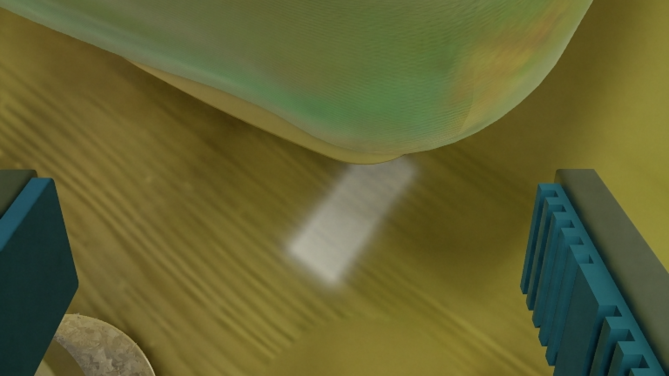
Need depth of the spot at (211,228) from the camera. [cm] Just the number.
32.1

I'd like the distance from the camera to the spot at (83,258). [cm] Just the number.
32.5

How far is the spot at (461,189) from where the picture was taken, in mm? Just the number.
314

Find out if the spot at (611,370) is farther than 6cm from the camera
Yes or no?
Yes.

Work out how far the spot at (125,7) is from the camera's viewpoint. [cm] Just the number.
12.0

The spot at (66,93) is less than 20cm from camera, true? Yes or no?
No.

